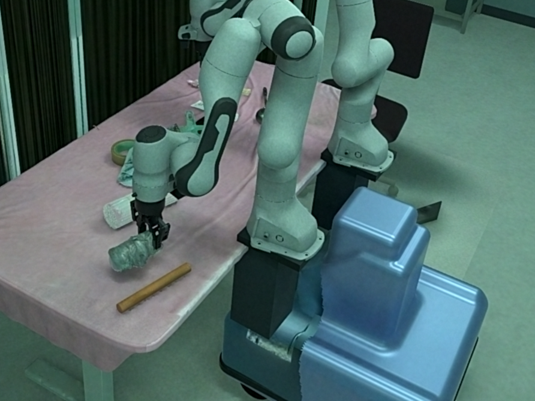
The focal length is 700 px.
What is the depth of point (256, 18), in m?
1.59
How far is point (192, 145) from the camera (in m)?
1.67
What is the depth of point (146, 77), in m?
3.10
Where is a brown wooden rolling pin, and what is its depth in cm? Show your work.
Location: (141, 293)
Endpoints: (117, 309), (190, 266)
Size in the image = √((190 − 117)² + (309 − 266)²) = 85 px
True size ≈ 21.9 cm
Distance = focal length × true size ÷ size in the image = 700 × 21.9 ÷ 85 = 180.4 cm
